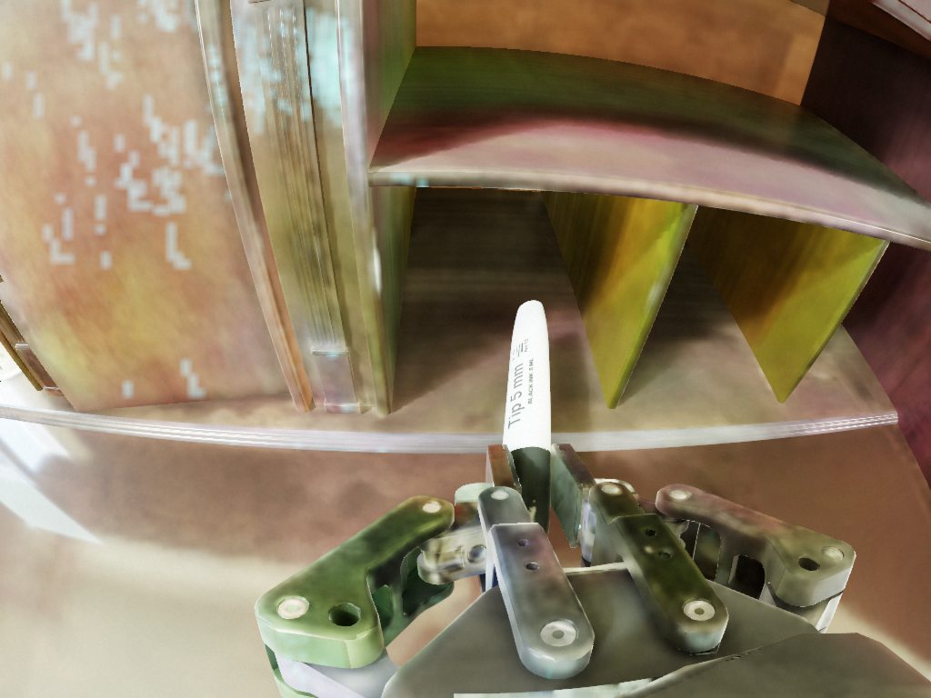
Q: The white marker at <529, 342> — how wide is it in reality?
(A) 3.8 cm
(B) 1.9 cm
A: (B) 1.9 cm
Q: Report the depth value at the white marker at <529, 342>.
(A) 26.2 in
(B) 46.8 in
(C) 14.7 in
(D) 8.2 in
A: (D) 8.2 in
